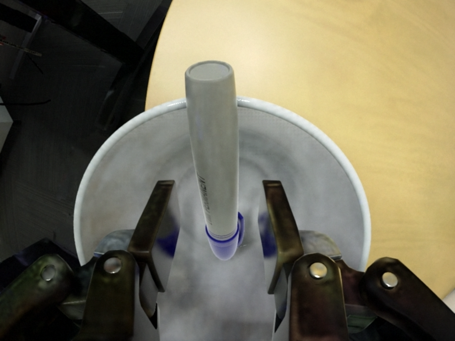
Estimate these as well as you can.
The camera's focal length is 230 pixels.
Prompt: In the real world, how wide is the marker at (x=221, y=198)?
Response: 1.4 cm or so.

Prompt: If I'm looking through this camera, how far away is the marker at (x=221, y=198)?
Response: 8.1 cm from the camera.

